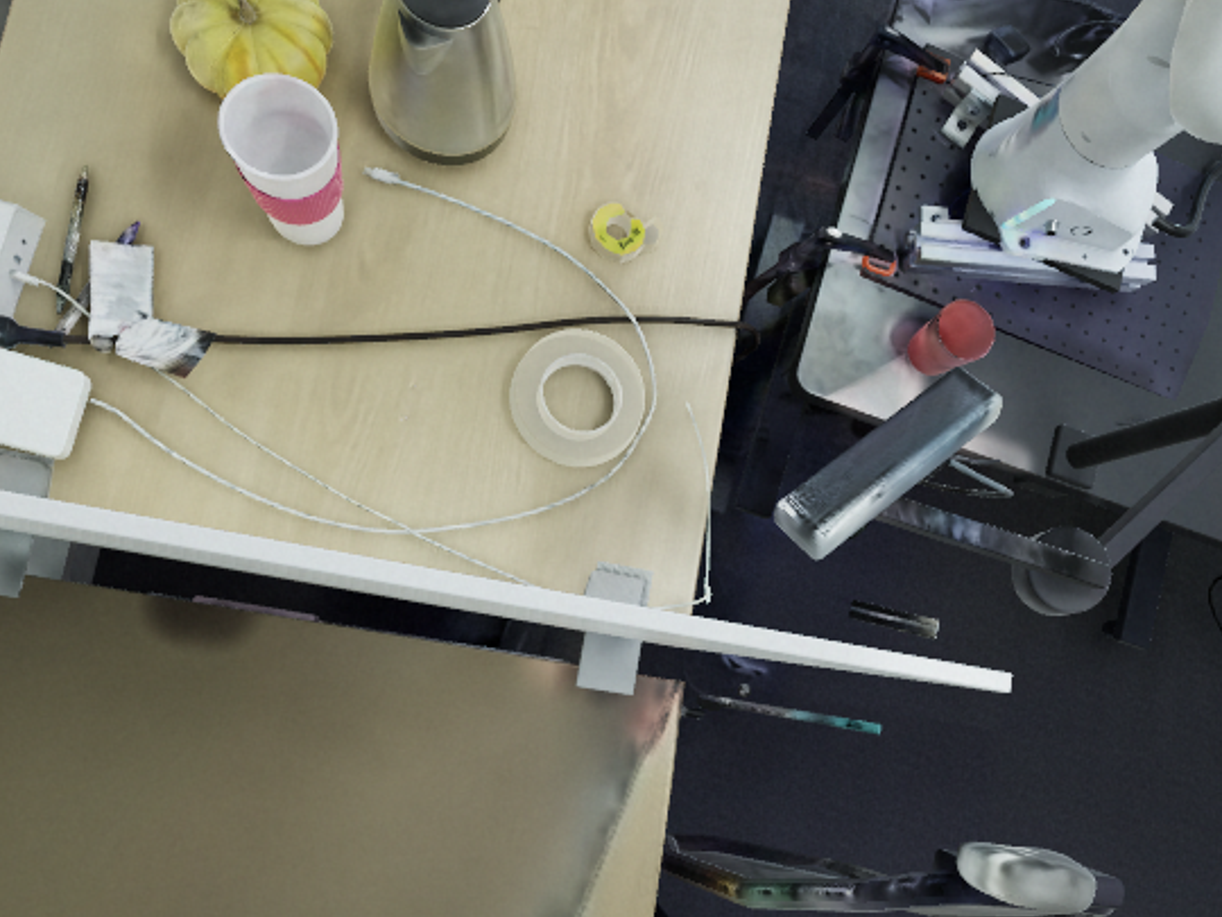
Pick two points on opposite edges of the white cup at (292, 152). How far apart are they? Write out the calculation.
Actual size ≈ 16.3 cm
Opposite edges: (249, 78), (337, 230)
Size in the image = sqrt((337 - 249)^2 + (230 - 78)^2) = 176 px
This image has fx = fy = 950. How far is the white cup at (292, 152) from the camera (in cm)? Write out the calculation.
Distance from the camera = focal length * actual size / size in the image = 950 * 16.3 / 176 = 88.0 cm
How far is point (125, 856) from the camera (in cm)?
83.7
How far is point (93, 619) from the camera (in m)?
0.850
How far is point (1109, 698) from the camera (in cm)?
200.7
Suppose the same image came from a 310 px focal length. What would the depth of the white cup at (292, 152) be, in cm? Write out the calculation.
Distance from the camera = focal length * actual size / size in the image = 310 * 16.3 / 176 = 28.7 cm
